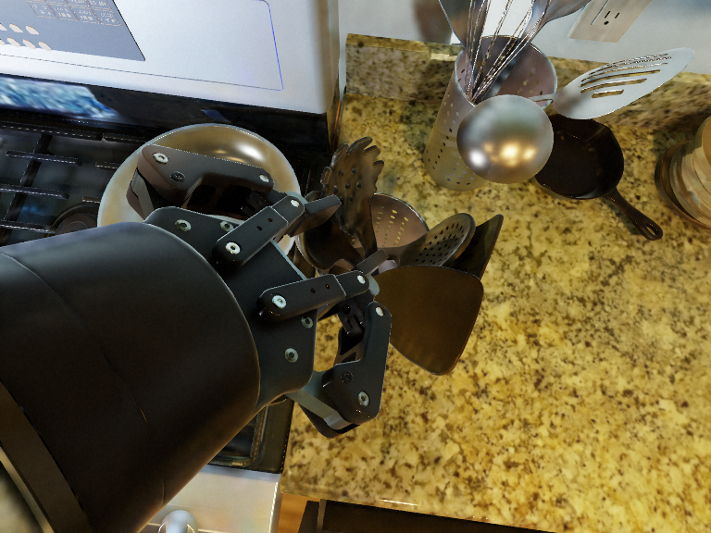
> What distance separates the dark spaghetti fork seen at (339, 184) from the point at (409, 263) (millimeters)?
Around 99 mm.
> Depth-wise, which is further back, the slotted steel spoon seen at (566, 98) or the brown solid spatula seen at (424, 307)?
The slotted steel spoon.
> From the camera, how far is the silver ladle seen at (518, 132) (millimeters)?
Around 298 mm.
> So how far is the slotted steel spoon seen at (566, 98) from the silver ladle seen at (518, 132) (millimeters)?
Around 76 mm.
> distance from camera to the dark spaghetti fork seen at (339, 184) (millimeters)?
Around 311 mm.
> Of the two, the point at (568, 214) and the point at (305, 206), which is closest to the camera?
The point at (305, 206).
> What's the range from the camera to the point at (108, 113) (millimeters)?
Around 524 mm.
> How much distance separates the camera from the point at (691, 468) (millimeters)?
Around 446 mm.
